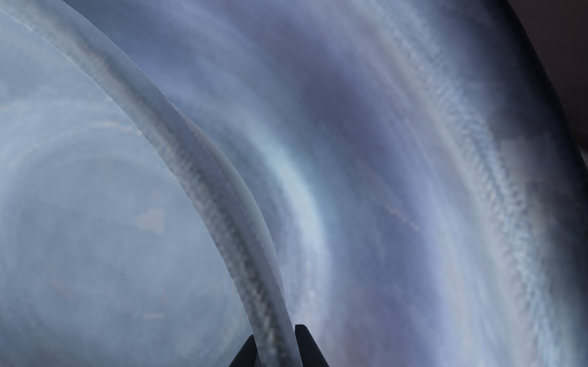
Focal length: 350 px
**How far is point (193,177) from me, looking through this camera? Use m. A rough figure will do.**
0.07 meters

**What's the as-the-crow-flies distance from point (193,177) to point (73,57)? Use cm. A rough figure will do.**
3 centimeters

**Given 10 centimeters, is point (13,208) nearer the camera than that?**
no

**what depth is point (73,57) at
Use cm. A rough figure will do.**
7 centimeters

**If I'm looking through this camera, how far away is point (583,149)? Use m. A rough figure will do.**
0.16 meters

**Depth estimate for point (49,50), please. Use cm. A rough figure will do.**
13 centimeters

